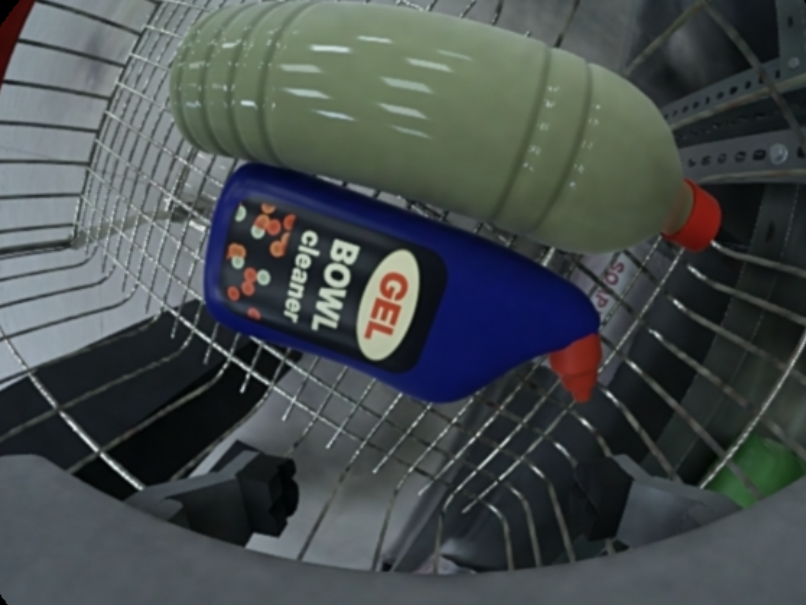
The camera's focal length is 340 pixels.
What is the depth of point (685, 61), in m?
0.343
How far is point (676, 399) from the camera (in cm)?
50.8
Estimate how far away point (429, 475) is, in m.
0.218
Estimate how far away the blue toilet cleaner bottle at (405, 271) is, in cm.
15.2
